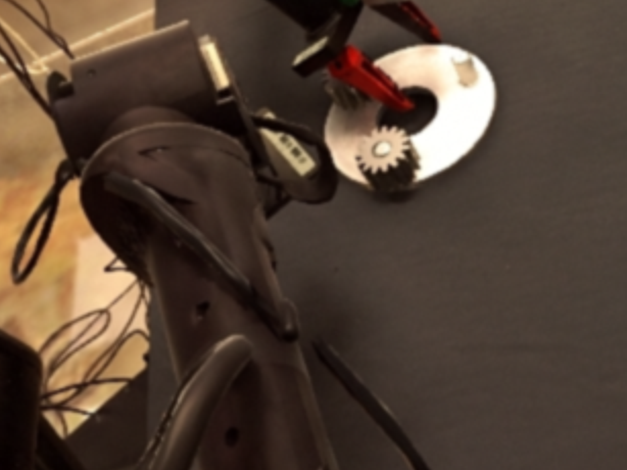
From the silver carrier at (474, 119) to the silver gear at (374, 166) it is 8.5 cm.
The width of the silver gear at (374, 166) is 4.1 cm.
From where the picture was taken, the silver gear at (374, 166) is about 64.1 cm away.
